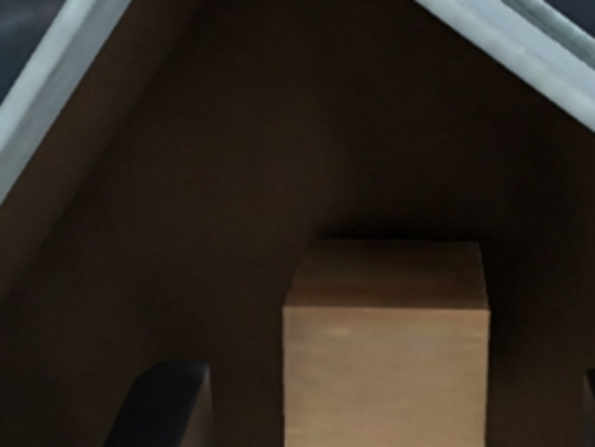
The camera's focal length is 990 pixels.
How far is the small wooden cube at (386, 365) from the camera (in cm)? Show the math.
Physical size: about 2.9 cm
Opposite edges: (282, 363), (487, 367)
Size in pixels = sqrt((487 - 282)^2 + (367 - 363)^2) = 205 px
Distance = focal length * physical size / size in pixels = 990 * 2.9 / 205 = 14.0 cm
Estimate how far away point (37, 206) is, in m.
0.137
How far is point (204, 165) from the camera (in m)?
0.166
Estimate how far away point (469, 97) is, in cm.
16.3
